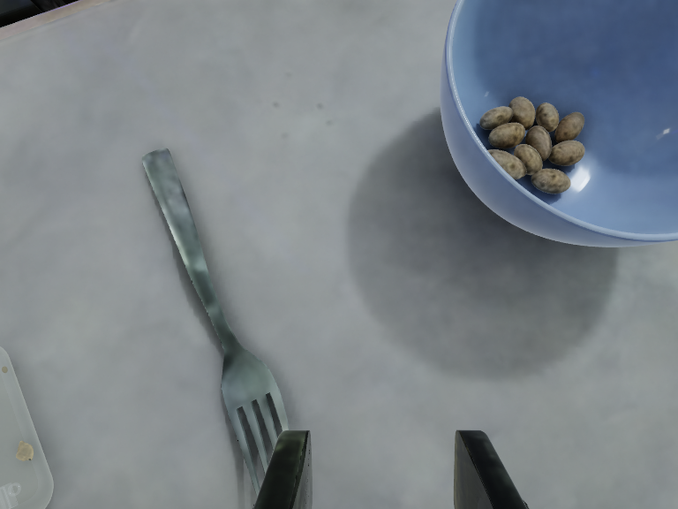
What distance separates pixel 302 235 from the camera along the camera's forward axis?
0.217m

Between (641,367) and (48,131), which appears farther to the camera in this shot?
(48,131)

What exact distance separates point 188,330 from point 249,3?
0.679ft

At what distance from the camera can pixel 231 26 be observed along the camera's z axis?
9.74 inches

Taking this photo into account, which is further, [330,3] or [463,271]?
[330,3]

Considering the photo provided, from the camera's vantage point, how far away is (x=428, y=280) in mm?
211

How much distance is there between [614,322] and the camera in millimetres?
205

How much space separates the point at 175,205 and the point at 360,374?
0.135 m

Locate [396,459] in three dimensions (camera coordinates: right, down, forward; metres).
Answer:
(0.029, 0.102, 0.190)

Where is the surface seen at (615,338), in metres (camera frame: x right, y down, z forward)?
(0.153, 0.046, 0.203)

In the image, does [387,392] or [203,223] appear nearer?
[387,392]

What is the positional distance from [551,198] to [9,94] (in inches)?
12.60

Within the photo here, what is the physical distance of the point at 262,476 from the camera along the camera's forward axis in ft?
0.621

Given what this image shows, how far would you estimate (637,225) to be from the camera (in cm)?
17.9

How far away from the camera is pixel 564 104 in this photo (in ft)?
0.742

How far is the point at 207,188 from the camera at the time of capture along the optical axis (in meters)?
0.223

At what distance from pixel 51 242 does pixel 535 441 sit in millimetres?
276
